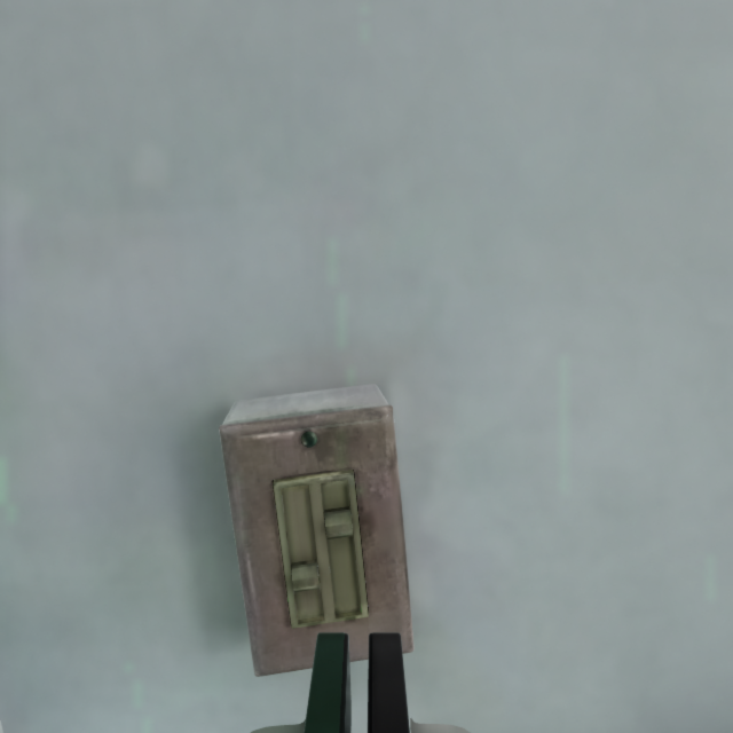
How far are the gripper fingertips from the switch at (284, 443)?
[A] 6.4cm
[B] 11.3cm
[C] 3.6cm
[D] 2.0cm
[B]
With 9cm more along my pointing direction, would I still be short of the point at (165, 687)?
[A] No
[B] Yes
[B]
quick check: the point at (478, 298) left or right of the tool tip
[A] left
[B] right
[B]
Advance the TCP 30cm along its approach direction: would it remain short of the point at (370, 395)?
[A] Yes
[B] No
[B]
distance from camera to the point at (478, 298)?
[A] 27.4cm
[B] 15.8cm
[A]
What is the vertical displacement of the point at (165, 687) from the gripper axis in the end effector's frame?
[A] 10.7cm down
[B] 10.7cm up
[A]
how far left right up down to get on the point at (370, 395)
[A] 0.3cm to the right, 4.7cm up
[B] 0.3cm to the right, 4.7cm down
[A]
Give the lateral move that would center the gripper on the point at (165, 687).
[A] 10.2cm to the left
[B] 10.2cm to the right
[A]
